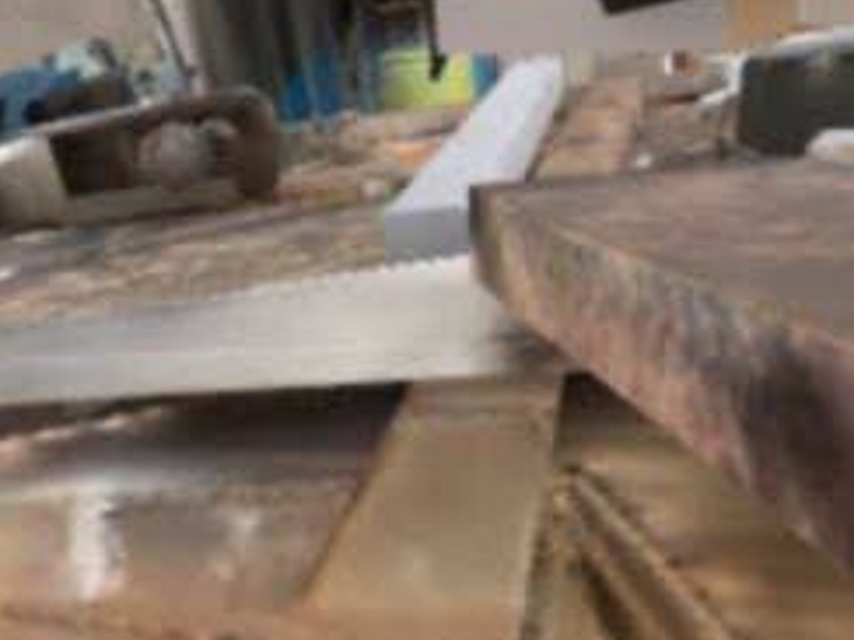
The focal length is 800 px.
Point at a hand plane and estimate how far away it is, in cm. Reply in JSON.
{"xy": [215, 148], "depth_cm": 43.4}
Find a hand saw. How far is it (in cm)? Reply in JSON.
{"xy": [176, 358], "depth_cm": 18.3}
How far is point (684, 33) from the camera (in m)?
0.145
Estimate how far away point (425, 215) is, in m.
0.240
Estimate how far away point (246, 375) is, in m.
0.167
